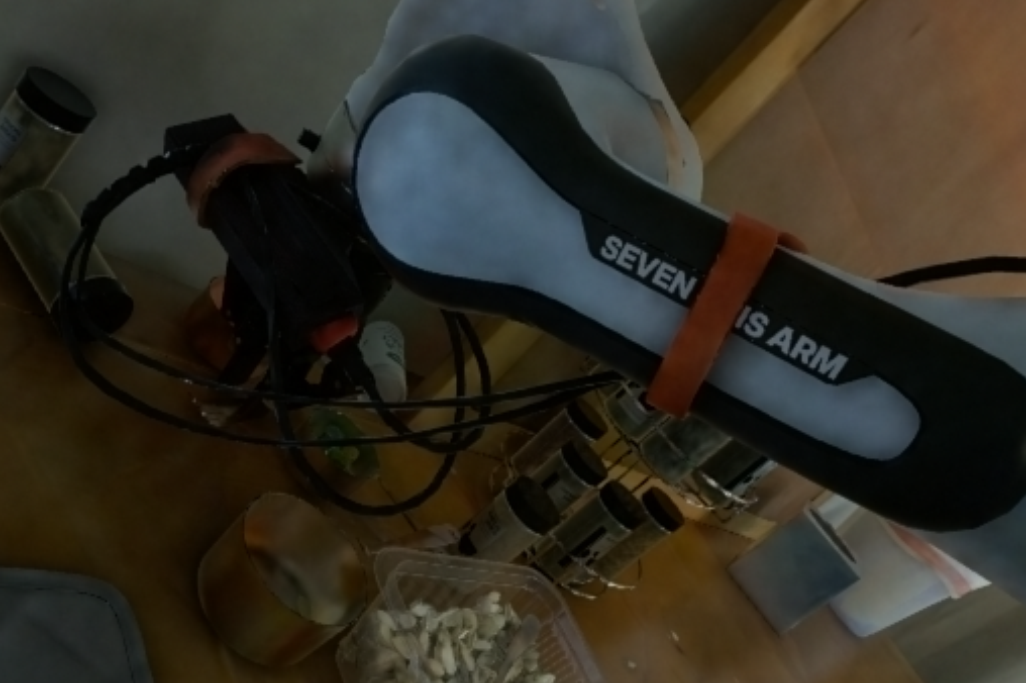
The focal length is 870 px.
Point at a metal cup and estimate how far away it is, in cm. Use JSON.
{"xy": [267, 562], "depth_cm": 50.7}
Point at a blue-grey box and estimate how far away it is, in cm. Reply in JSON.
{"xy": [790, 591], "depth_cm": 114.0}
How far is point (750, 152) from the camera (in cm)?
71.1
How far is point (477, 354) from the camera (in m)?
0.48
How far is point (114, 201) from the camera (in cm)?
41.1
